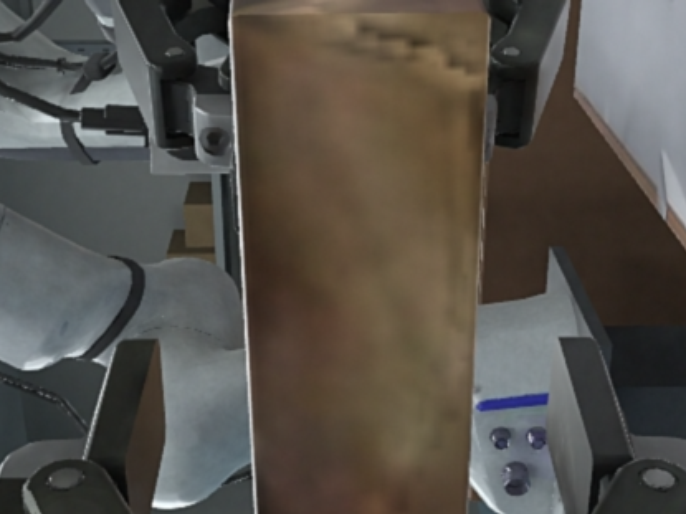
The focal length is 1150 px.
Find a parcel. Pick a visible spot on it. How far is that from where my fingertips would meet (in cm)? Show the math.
Where the fingertips would meet: pixel (357, 367), depth ≈ 20.8 cm
Parcel: pixel (314, 119), depth ≈ 20.2 cm
Forward = object depth − fingertip depth = 20.2 − 20.8 = -0.6 cm
Right of the fingertips ≈ -0.7 cm
Down from the fingertips ≈ -4.4 cm
Straight-line distance = √(forward² + right² + down²) = √((-0.6)² + (-0.7)² + (-4.4)²) = 4.5 cm
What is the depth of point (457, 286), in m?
0.218
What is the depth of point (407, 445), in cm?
23.3
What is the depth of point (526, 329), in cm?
94.5
